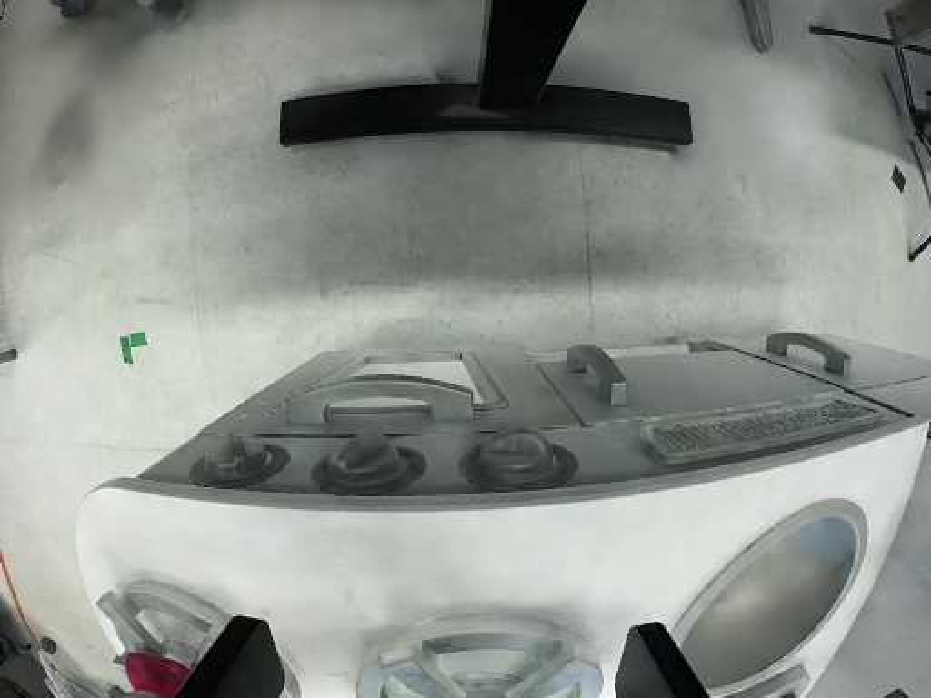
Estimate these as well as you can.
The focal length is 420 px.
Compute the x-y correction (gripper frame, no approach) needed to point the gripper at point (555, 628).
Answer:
right 4.7 centimeters / down 7.2 centimeters
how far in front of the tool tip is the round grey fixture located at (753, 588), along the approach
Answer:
14.5 centimeters
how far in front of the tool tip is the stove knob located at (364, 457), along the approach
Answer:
11.9 centimeters
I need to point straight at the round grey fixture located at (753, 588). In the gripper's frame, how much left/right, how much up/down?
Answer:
right 22.4 centimeters / down 13.0 centimeters
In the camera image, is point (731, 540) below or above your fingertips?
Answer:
above
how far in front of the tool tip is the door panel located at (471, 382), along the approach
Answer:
30.8 centimeters
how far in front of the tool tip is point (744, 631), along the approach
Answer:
12.8 centimeters
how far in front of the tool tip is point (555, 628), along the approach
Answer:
8.0 centimeters
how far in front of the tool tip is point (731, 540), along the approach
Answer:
8.2 centimeters
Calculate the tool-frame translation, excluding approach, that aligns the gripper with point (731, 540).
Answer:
right 13.4 centimeters / down 3.6 centimeters
